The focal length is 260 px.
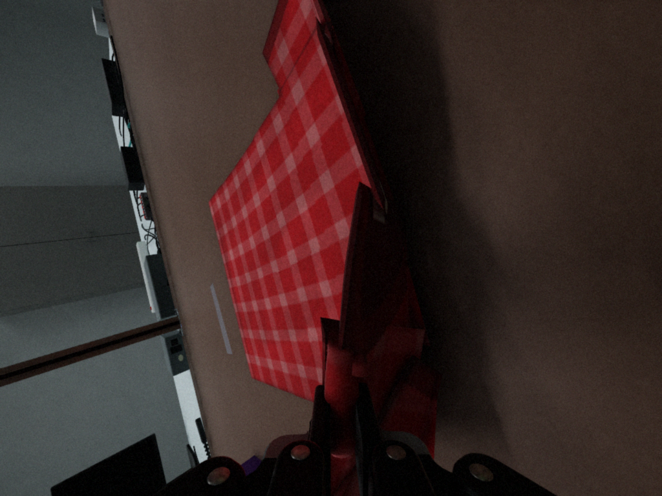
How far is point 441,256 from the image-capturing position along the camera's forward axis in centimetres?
15.3

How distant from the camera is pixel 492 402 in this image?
144 mm

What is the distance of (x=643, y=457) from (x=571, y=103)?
0.468 ft

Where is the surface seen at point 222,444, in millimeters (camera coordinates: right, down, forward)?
(-274, 496, 666)

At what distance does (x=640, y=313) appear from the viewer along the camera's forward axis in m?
0.098

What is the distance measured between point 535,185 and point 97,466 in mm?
1605

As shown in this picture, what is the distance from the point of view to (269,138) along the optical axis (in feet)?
0.849

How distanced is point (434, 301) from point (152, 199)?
0.935 metres

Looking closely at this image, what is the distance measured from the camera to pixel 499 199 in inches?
4.97

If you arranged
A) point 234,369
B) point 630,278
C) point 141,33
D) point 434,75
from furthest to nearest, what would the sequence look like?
point 141,33 → point 234,369 → point 434,75 → point 630,278

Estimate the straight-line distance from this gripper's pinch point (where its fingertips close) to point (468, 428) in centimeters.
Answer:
10.0

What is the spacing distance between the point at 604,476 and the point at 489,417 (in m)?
0.045

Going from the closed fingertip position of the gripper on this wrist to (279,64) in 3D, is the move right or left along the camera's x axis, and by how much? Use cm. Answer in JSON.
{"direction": "left", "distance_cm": 4.9}

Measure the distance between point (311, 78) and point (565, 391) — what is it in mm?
244

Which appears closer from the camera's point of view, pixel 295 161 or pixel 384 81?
pixel 384 81

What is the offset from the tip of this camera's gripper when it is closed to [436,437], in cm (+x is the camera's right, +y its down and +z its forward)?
(6.6, 6.1, 6.6)

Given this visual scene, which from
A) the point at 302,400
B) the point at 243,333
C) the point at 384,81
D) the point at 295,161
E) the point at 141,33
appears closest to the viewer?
the point at 384,81

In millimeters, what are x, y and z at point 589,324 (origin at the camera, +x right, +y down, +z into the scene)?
(108, 32, 109)

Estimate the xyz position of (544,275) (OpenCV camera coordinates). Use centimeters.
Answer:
(9.6, 1.2, 11.8)

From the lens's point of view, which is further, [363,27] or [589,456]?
[363,27]

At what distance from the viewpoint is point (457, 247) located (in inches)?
5.71

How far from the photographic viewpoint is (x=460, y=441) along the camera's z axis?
163 mm

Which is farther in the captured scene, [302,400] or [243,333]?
[243,333]

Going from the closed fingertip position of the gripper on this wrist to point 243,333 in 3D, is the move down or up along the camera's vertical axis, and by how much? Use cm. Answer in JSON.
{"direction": "down", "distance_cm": 6.5}

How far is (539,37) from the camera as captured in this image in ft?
0.349

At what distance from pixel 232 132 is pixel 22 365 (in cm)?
79.1

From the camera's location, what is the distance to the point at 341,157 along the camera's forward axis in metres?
0.191
